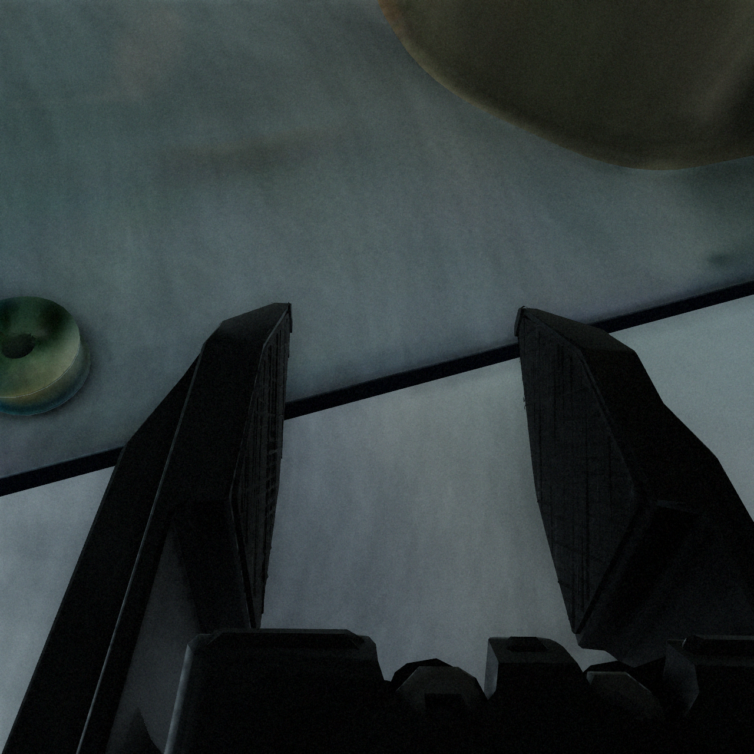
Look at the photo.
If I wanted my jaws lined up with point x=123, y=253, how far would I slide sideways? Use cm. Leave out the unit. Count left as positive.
6.0
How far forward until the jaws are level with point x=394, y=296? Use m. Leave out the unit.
0.026
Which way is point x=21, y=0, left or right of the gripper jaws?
left
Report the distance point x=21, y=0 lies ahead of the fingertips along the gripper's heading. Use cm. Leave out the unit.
10.1
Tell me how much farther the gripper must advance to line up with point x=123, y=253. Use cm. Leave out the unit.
3.0
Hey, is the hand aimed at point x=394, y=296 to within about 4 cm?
yep
